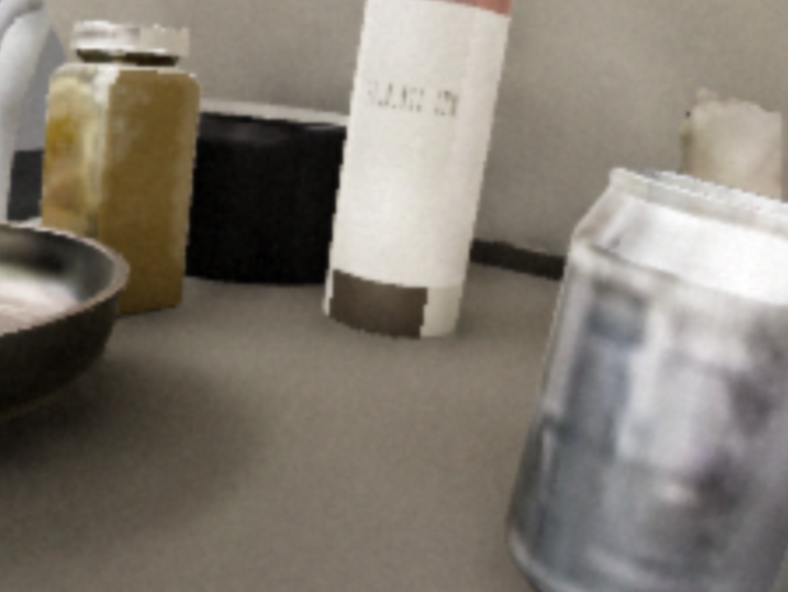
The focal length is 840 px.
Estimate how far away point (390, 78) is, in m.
0.287
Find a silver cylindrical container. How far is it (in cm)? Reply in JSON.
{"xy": [719, 523], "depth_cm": 14.1}
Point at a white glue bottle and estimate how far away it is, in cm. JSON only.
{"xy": [432, 103], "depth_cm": 28.8}
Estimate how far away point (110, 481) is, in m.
0.188
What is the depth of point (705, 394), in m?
0.134
